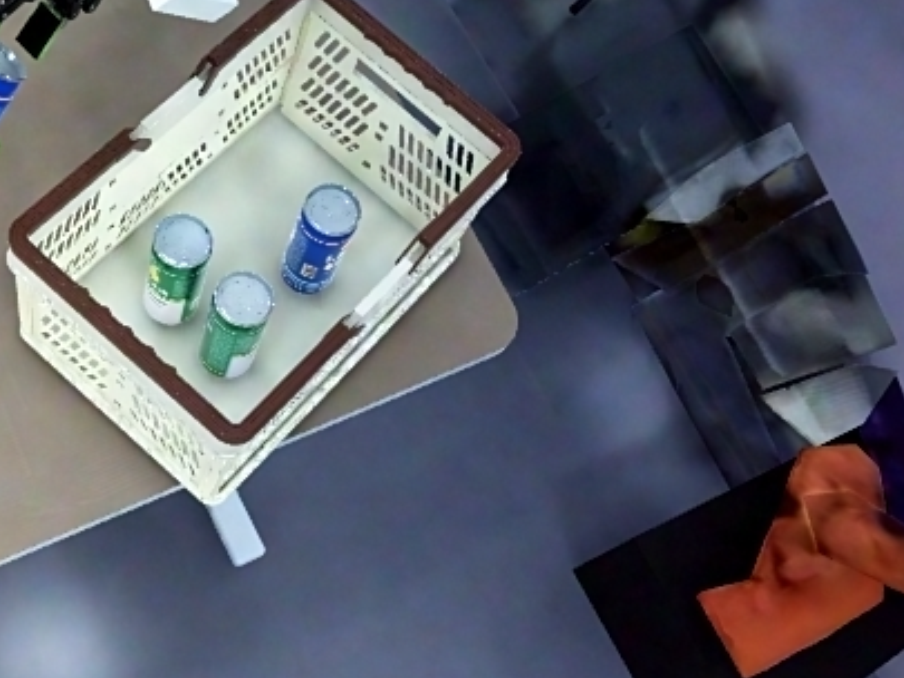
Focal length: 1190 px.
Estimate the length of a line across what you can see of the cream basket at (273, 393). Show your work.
True size ≈ 42.7 cm
Opposite edges: (85, 396), (415, 51)
Apparent size = √((415 − 85)² + (396 − 51)²) = 477 px
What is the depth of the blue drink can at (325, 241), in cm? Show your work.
True size ≈ 5.2 cm
Opposite edges: (294, 227), (345, 251)
Apparent size = √((345 − 294)² + (251 − 227)²) = 56 px
Depth = focal length × true size / apparent size = 1190 × 5.2 / 56 = 110.5 cm
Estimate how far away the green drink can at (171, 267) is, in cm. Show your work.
True size ≈ 5.2 cm
Opposite edges: (147, 263), (205, 274)
Apparent size = √((205 − 147)² + (274 − 263)²) = 59 px
Depth = focal length × true size / apparent size = 1190 × 5.2 / 59 = 104.9 cm
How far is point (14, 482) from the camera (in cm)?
107.3
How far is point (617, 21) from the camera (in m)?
2.534
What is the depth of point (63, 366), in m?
1.098
